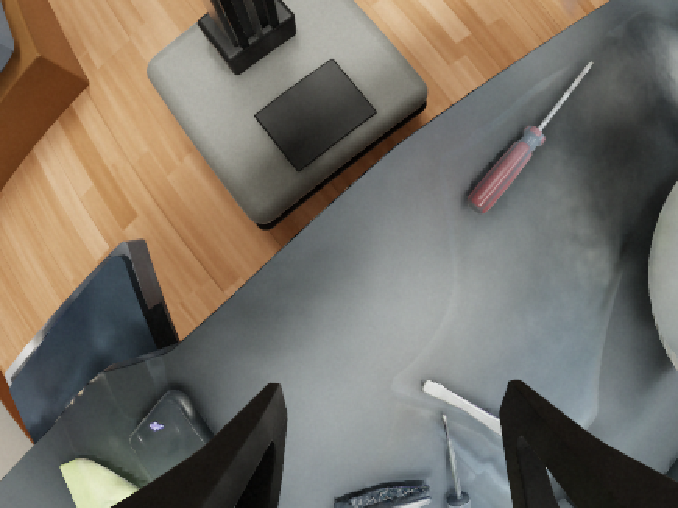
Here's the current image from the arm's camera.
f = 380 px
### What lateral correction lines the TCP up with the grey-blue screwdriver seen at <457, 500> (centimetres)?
5.0 cm right, more or less.

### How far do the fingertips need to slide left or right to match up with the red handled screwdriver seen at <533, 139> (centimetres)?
It comes to 8.6 cm right.

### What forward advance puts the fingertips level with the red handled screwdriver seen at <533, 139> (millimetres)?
140 mm or so.

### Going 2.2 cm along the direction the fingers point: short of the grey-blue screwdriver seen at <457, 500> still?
yes

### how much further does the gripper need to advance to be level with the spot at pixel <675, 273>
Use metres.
0.091 m along the approach axis.

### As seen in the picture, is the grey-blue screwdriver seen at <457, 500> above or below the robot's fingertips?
In the picture, the grey-blue screwdriver seen at <457, 500> is below the robot's fingertips.

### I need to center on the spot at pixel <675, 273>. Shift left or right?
Right, no doubt.

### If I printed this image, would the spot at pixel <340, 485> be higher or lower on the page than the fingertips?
In the image, the spot at pixel <340, 485> appears lower than the fingertips.

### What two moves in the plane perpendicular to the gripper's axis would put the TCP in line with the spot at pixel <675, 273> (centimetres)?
You'd move 17.9 cm right and 2.1 cm down.

